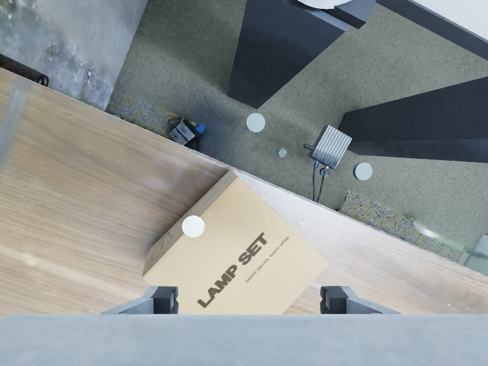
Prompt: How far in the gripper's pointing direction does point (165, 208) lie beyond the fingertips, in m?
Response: ~0.242 m

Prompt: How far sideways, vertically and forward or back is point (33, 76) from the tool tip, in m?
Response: Left 0.282 m, up 0.188 m, forward 0.242 m

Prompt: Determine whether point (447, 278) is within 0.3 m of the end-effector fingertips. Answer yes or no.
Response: No

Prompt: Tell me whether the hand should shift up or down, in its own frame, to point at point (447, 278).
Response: Down

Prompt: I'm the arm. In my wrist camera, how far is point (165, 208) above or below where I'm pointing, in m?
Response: Up 0.012 m

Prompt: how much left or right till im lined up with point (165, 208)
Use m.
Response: Left 0.110 m

